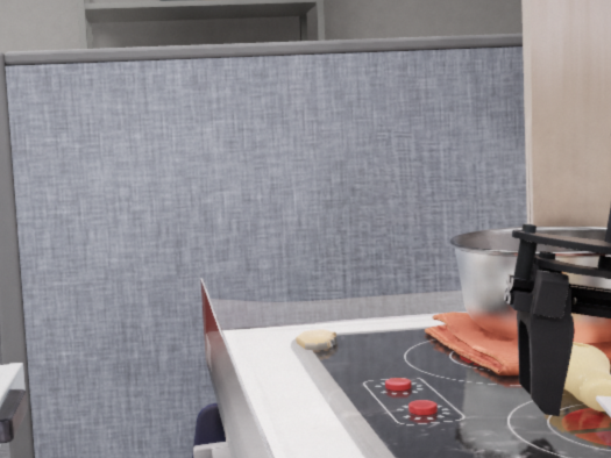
> The spot at 327,70 from the toy knife at pixel 592,370, distance? Tell me briefly.
Best guess: 338 millimetres.
> How distant is the spot at 520,114 from the spot at 70,399? Tell me briefly.
Just about 399 millimetres.
> Camera distance of the toy knife at pixel 592,370? Tell me briefly.
Somewhere near 369 millimetres.
> Give the 3D distance separating the spot at 414,319 and the spot at 300,77. Answer in a sentence.
They're about 196 millimetres apart.
> What distance is the spot at 327,70 from the camera at? Tell me briefly.
638 millimetres or so.
> If you measured from the camera, would the spot at 524,216 or the spot at 414,319 be closer? Tell me briefly.
Going with the spot at 414,319.
